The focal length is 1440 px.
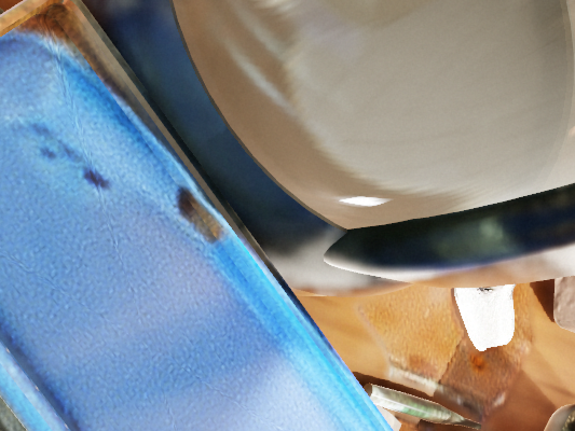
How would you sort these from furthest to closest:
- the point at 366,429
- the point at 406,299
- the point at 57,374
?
the point at 406,299 → the point at 366,429 → the point at 57,374

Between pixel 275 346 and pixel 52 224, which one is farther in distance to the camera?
pixel 275 346

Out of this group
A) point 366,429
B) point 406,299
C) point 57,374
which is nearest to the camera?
point 57,374

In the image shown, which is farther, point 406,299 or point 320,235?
point 406,299

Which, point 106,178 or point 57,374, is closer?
point 57,374

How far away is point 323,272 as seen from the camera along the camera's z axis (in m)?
0.381

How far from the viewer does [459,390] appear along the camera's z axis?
1.471ft

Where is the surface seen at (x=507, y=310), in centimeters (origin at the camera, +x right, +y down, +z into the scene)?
(7.0, 3.0, 45.9)

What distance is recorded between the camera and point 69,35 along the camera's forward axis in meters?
0.357

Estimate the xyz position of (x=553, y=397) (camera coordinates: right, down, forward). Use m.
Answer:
(0.087, 0.060, 0.473)

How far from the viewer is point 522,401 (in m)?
0.464

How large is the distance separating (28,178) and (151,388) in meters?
0.057

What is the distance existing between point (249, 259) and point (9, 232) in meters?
0.064

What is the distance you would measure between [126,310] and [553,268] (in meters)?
0.101

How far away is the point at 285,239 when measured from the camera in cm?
37.0

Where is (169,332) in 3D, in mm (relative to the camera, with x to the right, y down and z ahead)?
(-29, 28, 350)

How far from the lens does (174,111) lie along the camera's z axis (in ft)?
1.168

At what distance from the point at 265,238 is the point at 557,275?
7.7cm

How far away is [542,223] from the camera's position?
12.23 inches

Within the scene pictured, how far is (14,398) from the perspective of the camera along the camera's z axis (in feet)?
1.029

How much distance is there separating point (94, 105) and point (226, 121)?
3.3 cm

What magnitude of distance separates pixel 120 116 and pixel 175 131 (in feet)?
0.048

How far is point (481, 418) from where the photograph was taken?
1.480ft
